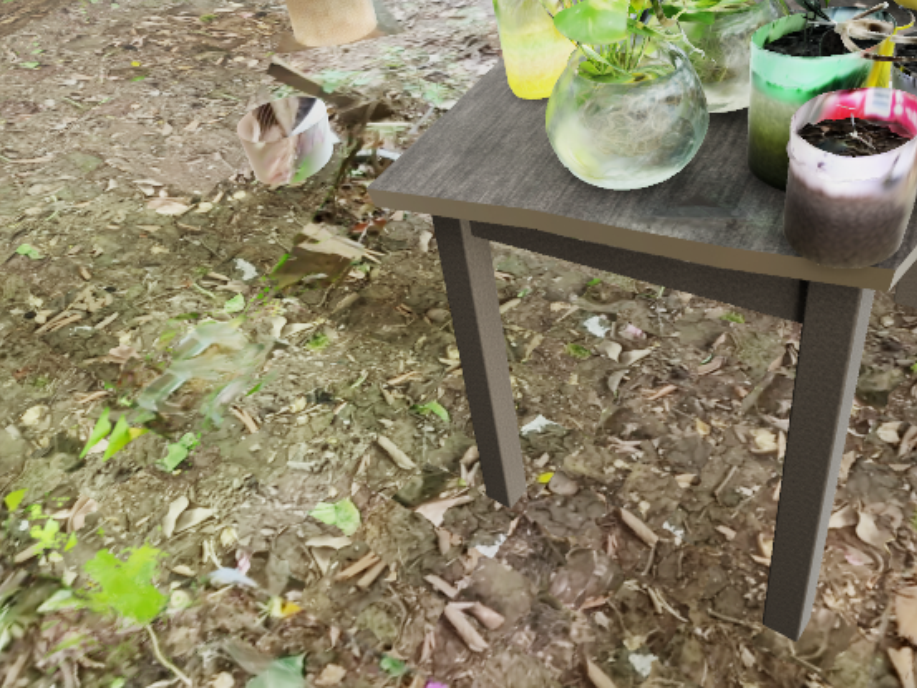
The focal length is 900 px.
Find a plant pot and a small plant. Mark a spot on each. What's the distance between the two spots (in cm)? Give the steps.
Plant pot: at (844, 163), depth ≈ 71.8 cm
Small plant: at (839, 32), depth ≈ 80.5 cm
Offset in the image plane ≈ 13.5 cm
Depth offset = 80.5 - 71.8 = 8.7 cm
Total distance = √(offset in the image plane² + depth offset²) = √(13.5² + 8.7²) = 16.1 cm
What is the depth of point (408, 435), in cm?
164.6
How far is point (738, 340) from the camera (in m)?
1.67
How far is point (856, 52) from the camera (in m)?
0.78
